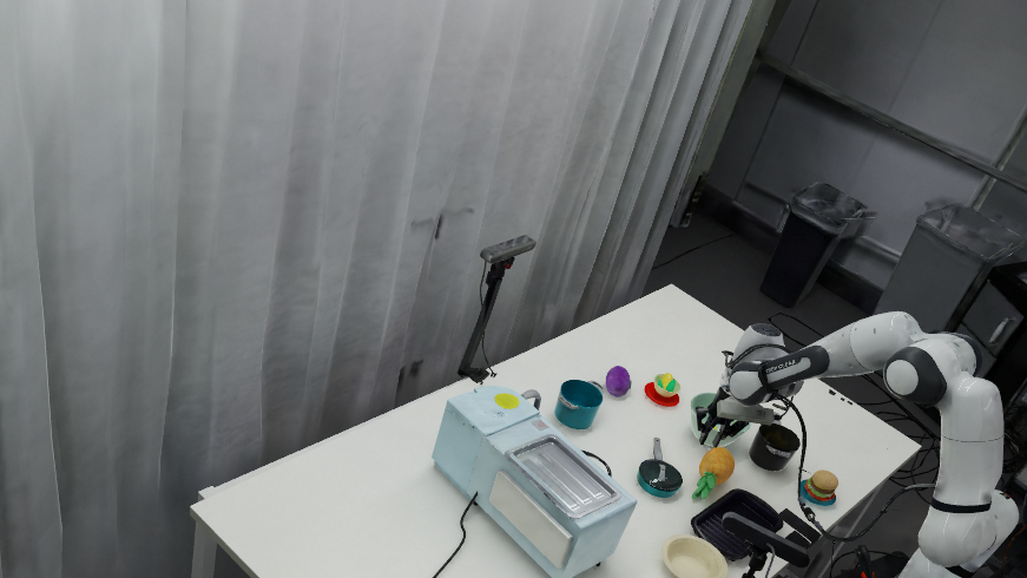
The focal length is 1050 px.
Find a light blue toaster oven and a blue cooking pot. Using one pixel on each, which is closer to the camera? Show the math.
Light blue toaster oven: pixel (478, 413), depth: about 234.4 cm
Blue cooking pot: pixel (584, 395), depth: about 277.4 cm
Depths: 234.4 < 277.4
Closer to the camera: light blue toaster oven
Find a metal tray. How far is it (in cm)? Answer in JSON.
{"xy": [571, 474], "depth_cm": 227.7}
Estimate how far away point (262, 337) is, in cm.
237.0
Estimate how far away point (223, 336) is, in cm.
225.5
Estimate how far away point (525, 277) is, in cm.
305.2
